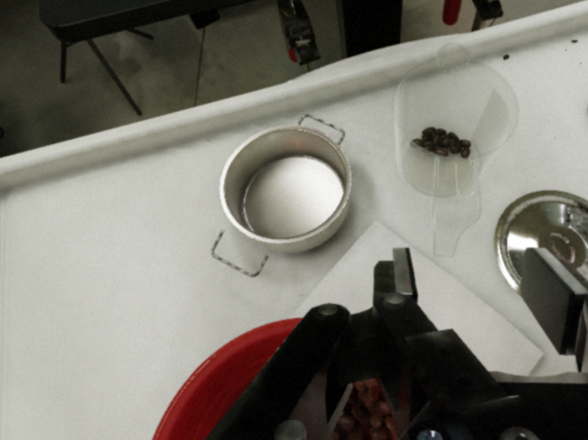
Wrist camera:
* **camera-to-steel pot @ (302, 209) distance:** 0.342 meters
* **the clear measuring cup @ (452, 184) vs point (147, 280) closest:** The clear measuring cup @ (452, 184)
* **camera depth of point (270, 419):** 0.084 meters
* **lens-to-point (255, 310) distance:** 0.322 meters
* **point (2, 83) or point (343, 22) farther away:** Point (2, 83)
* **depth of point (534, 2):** 1.272 meters
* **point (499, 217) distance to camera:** 0.312 meters
